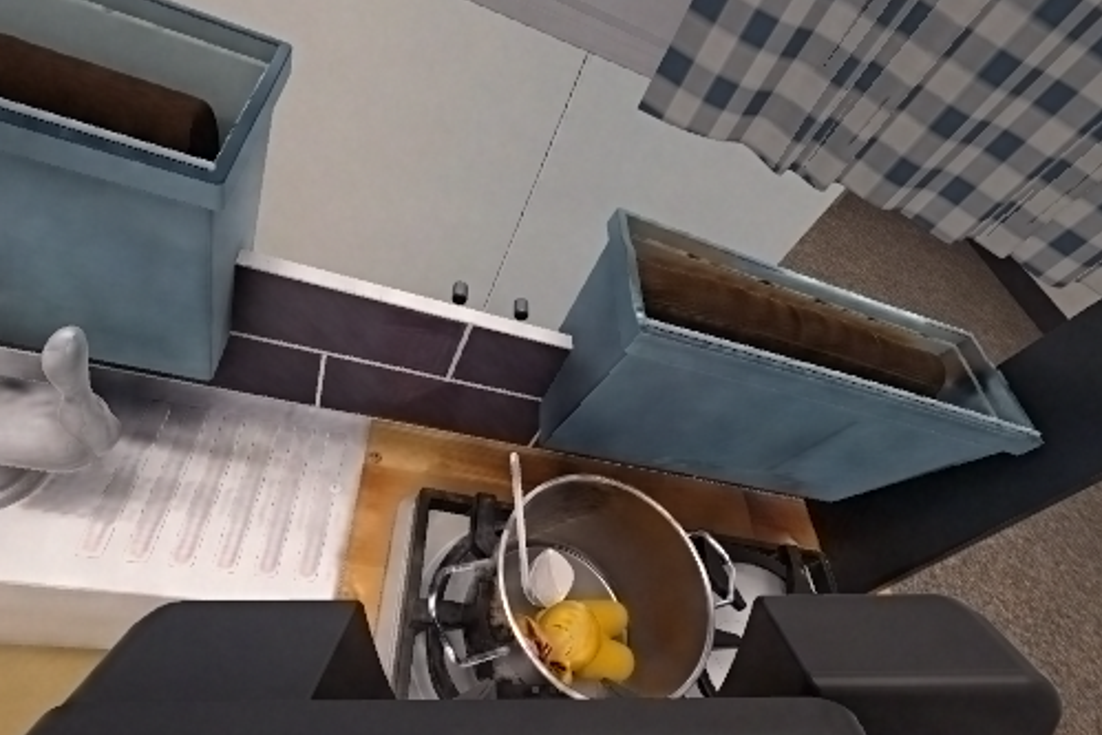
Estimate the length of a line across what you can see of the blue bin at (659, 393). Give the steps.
Real span ≈ 23.2 cm
Opposite edges: (563, 320), (961, 463)
Span in the image = sqrt((961 - 563)^2 + (463 - 320)^2) = 423 px
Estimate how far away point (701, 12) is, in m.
0.165
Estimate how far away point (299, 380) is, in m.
0.304
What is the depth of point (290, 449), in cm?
30.2
